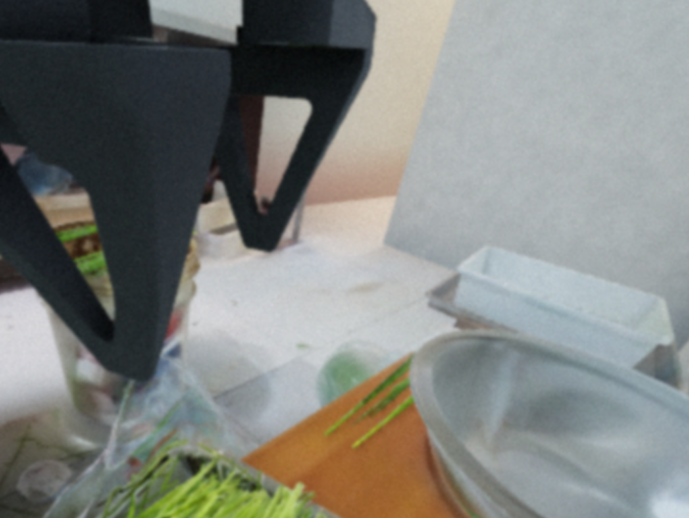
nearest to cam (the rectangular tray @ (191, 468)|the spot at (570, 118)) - the rectangular tray @ (191, 468)
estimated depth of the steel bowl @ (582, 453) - 19.3 inches
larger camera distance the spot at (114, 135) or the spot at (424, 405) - the spot at (424, 405)
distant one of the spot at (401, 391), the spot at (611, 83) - the spot at (611, 83)
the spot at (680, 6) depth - 64.3 inches
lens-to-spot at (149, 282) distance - 2.4 inches
